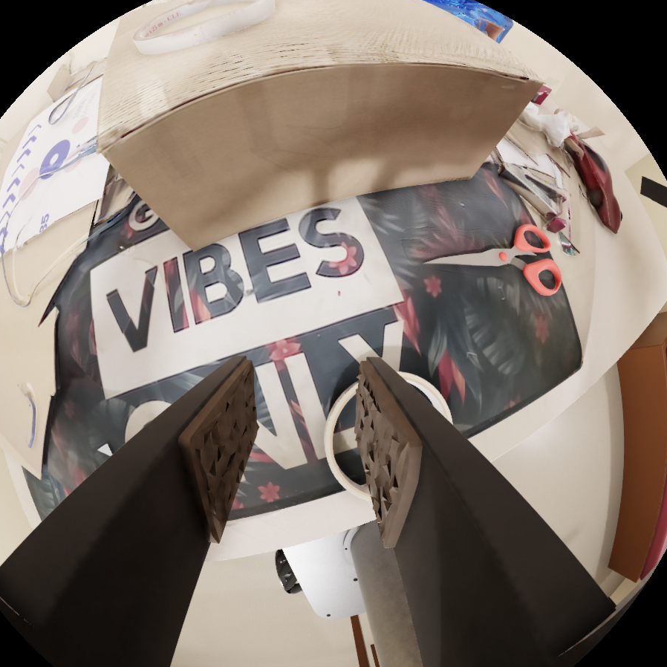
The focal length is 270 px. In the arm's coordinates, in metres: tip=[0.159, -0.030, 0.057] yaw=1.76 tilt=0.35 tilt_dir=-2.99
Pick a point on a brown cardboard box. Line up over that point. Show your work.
Brown cardboard box: pixel (339, 55)
Going straight down, the gripper lands at: (307, 390)
Error right in the picture ≈ 0.012 m
Error up in the picture ≈ 0.143 m
Picture right, in the arm's axes = (cos(yaw), sin(yaw)) = (cos(1.76), sin(1.76)) = (-0.188, 0.982)
Picture up, in the arm's axes = (-sin(yaw), cos(yaw)) = (-0.982, -0.188)
Move = error right × picture right + error up × picture up = 0.012 × (-0.188, 0.982) + 0.143 × (-0.982, -0.188) = (-0.143, -0.015) m
Target = tip + move = (0.159, -0.030) + (-0.143, -0.015) = (0.016, -0.045) m
Length of the move = √((-0.143)² + (-0.015)²) = 0.144 m
Lined up before the move (within 0.02 m)? 0.144 ≥ 0.02, so no
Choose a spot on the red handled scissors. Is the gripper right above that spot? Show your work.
Red handled scissors: pixel (497, 256)
Going straight down, the gripper lands at: (307, 390)
Error right in the picture ≈ 0.151 m
Error up in the picture ≈ 0.104 m
Picture right, in the arm's axes = (cos(yaw), sin(yaw)) = (cos(1.76), sin(1.76)) = (-0.188, 0.982)
Picture up, in the arm's axes = (-sin(yaw), cos(yaw)) = (-0.982, -0.188)
Move = error right × picture right + error up × picture up = 0.151 × (-0.188, 0.982) + 0.104 × (-0.982, -0.188) = (-0.131, 0.129) m
Target = tip + move = (0.159, -0.030) + (-0.131, 0.129) = (0.028, 0.099) m
Length of the move = √((-0.131)² + 0.129²) = 0.184 m
Lined up (within 0.02 m)? 0.184 ≥ 0.02, so no
